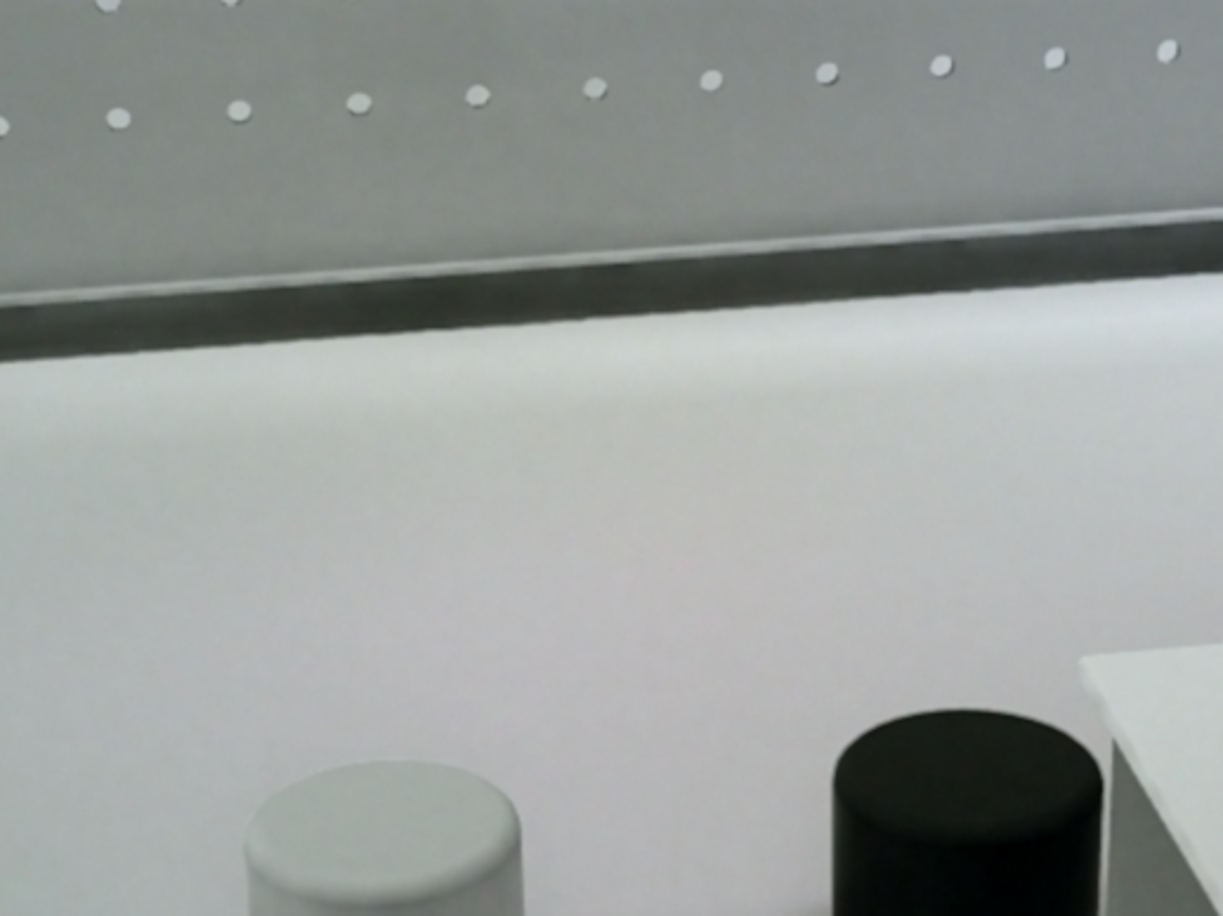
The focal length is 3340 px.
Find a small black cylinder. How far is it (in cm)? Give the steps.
Pixel: (947, 801)
Edge pixels: (831, 862), (1102, 862)
Span in the image = 1102 - 831 = 271 px
Physical span ≈ 3.9 cm
Depth = focal length · physical span / span in the image = 3340 · 3.9 / 271 = 48.1 cm
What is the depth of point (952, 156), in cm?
74.9
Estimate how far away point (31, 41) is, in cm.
70.8
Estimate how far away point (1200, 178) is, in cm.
75.9
